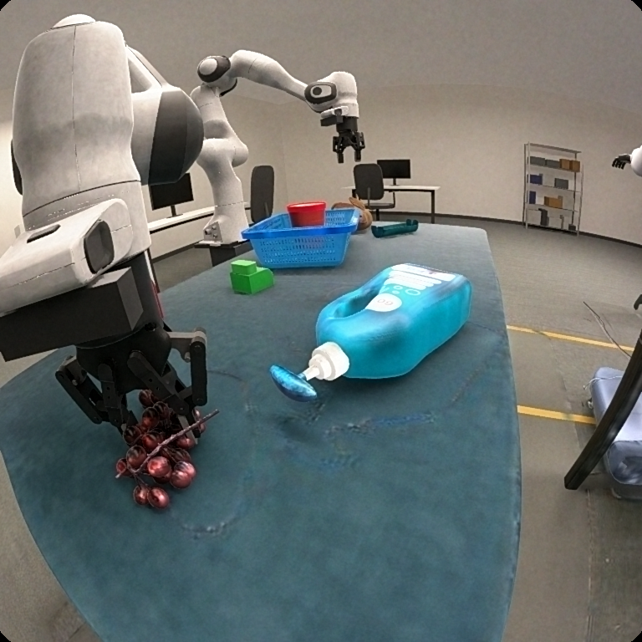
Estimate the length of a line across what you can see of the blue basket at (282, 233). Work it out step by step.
Physical size ≈ 22.6 cm
Opposite edges: (250, 241), (350, 236)
Size in pixels = √((350 - 250)² + (241 - 236)²) = 100 px
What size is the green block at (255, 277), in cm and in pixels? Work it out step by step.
Physical size ≈ 8.8 cm
Opposite edges: (230, 277), (273, 277)
Size in pixels = 273 - 230 = 43 px
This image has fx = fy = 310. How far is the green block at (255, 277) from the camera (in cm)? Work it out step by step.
Depth = focal length · physical size / size in pixels = 310 · 8.8 / 43 = 63.4 cm
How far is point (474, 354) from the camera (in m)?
0.341
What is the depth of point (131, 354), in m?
0.190
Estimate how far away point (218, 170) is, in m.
0.922
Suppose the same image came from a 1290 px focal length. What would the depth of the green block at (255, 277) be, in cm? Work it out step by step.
Depth = focal length · physical size / size in pixels = 1290 · 8.8 / 43 = 264.0 cm
